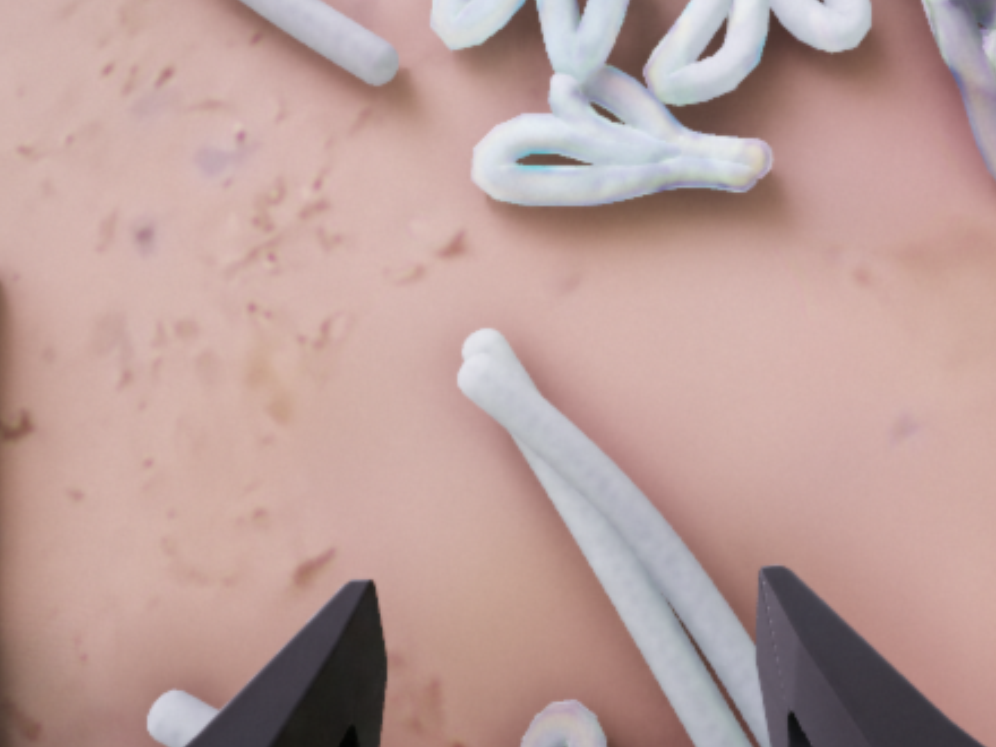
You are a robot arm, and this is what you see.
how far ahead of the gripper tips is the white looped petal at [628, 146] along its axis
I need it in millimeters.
56 mm
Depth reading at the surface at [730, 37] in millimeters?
144 mm
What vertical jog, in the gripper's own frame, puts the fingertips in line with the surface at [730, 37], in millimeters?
54 mm up
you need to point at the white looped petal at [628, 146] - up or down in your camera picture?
up
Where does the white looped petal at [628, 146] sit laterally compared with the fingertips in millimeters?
10 mm right
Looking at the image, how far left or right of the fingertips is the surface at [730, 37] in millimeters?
26 mm right
